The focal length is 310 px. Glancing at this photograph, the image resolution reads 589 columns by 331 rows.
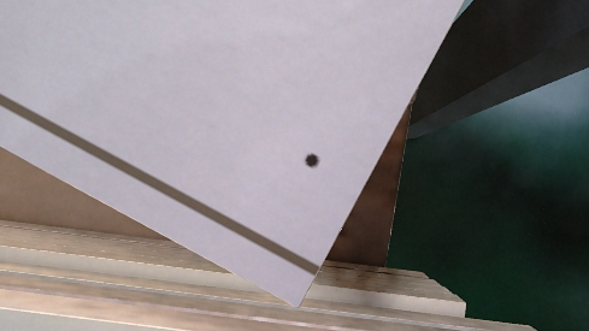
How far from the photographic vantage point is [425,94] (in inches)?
24.17

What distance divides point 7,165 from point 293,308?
339 mm

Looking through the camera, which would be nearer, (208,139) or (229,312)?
(208,139)

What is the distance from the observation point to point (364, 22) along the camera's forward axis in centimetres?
13.9

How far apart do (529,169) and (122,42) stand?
4.081ft

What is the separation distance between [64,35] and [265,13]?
9.1cm

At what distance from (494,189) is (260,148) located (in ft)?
3.707

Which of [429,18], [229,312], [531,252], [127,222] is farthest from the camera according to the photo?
[531,252]

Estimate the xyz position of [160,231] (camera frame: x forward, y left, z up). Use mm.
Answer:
(142, 59, -30)

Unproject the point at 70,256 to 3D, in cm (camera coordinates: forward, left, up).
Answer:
(26.2, 18.1, -7.5)

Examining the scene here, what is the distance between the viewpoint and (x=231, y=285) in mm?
251

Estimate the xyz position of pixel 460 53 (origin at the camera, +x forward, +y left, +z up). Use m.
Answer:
(0.461, -0.258, 0.171)

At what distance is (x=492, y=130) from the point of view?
1022 mm

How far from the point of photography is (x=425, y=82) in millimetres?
608

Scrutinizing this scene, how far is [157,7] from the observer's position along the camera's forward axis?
0.146 metres

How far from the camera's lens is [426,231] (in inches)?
40.27

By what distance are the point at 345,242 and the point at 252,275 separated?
197mm

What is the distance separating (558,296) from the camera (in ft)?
3.219

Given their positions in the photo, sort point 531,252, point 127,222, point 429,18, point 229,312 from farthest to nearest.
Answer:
point 531,252, point 127,222, point 229,312, point 429,18

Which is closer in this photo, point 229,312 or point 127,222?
point 229,312

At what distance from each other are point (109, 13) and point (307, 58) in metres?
0.092

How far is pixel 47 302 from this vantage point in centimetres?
15.8

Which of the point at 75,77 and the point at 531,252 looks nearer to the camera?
the point at 75,77
